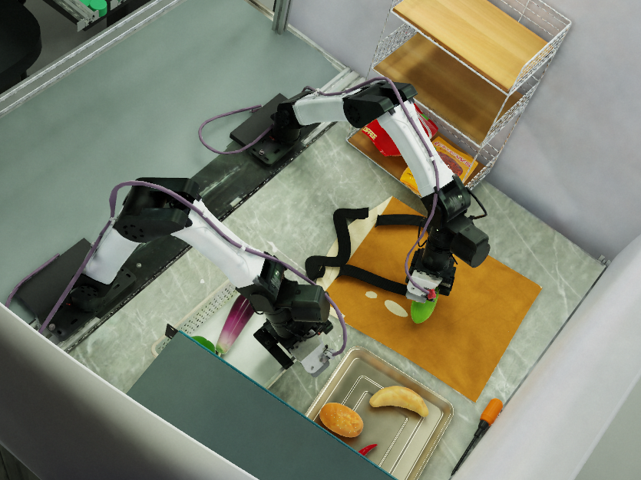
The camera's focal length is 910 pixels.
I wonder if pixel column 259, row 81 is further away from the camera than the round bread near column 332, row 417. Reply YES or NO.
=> YES.
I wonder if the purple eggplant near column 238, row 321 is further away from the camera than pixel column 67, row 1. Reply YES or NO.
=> NO.
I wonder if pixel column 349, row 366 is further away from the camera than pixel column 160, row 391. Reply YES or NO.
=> YES.
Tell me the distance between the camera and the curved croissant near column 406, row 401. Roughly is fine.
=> 179cm.
